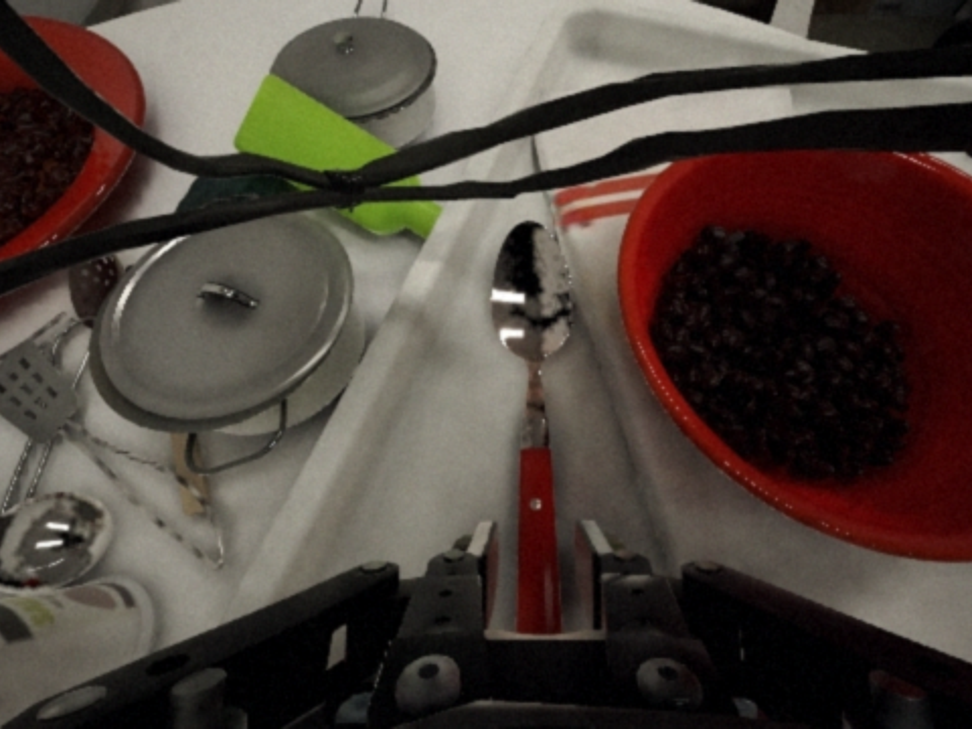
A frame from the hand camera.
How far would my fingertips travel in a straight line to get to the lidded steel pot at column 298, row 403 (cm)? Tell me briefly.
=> Around 11.3 centimeters, I'd say.
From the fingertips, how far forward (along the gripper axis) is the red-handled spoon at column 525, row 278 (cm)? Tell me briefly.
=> That'd be 3.6 centimeters.
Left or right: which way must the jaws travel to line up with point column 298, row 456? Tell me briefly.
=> Left, I think.
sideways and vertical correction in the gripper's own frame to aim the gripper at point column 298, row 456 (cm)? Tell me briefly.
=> The gripper should go 10.6 centimeters left and 3.0 centimeters up.
